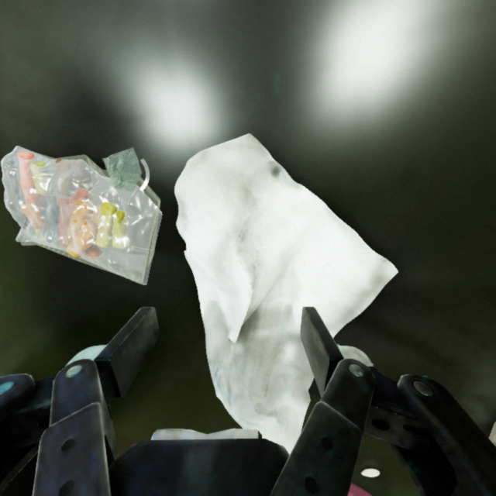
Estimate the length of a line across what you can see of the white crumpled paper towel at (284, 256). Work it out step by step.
Real size ≈ 12.7 cm
Endpoints: (206, 343), (329, 208)
Apparent size = √((329 - 206)² + (343 - 208)²) = 183 px
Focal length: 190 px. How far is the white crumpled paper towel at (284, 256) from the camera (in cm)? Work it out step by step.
Depth = focal length × real size / apparent size = 190 × 12.7 / 183 = 13.2 cm
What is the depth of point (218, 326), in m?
0.142
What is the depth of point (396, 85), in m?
0.109
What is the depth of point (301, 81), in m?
0.116
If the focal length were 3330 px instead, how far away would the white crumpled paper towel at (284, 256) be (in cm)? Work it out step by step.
Depth = focal length × real size / apparent size = 3330 × 12.7 / 183 = 231.1 cm
